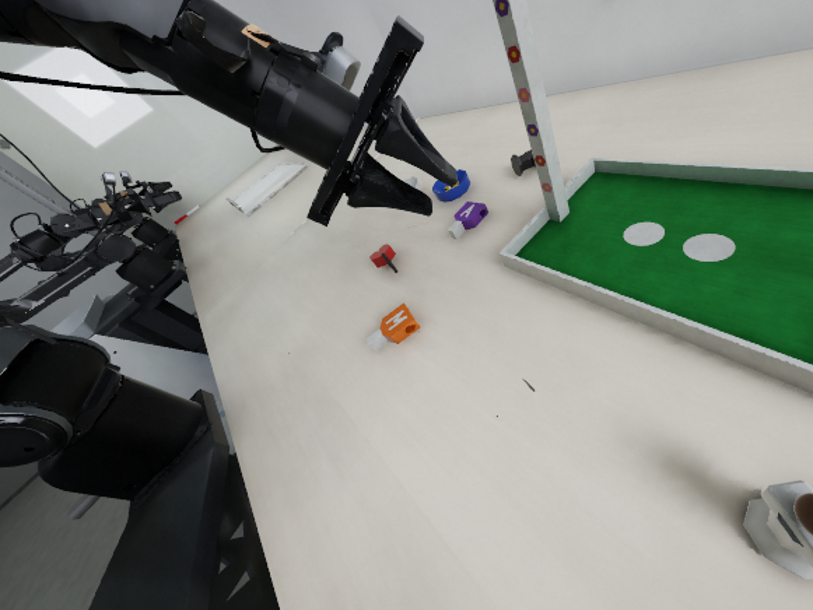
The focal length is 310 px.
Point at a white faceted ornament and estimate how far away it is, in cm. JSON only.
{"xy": [809, 544], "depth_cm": 11.6}
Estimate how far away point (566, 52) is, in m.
0.49
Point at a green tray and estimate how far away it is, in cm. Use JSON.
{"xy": [704, 258], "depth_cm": 23.5}
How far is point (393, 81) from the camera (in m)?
0.20
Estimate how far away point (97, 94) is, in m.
1.35
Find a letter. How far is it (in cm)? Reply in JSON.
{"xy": [468, 211], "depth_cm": 40.8}
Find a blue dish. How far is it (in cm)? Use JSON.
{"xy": [440, 192], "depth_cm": 48.6}
